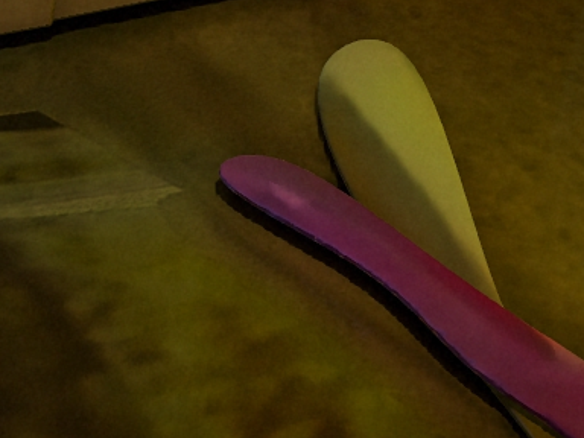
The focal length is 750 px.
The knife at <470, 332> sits 15.2 cm from the camera.
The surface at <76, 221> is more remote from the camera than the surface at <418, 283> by 3.3 cm.
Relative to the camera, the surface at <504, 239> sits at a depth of 17.9 cm.
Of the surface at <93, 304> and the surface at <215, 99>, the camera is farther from the surface at <215, 99>.
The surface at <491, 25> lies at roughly 24.0 cm from the camera.
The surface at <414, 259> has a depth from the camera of 16.6 cm.
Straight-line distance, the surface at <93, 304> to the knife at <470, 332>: 8.6 cm.
